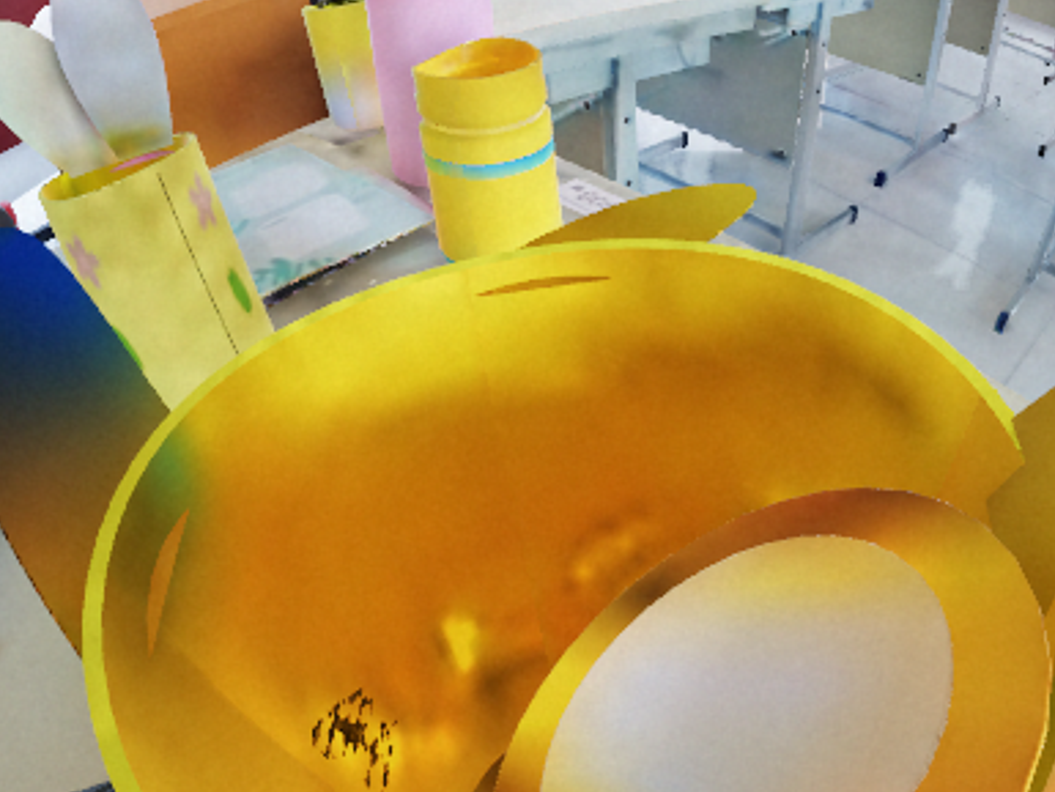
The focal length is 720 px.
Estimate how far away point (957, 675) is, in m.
0.031
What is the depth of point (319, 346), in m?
0.063
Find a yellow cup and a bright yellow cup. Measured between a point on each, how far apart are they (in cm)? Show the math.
Yellow cup: pixel (511, 141), depth ≈ 31.6 cm
Bright yellow cup: pixel (565, 538), depth ≈ 10.2 cm
Difference across the image ≈ 14.6 cm
Depth difference = 31.6 − 10.2 = 21.4 cm
Total distance = √(difference across the image² + depth difference²) = √(14.6² + 21.4²) = 25.9 cm
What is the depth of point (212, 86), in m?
1.017
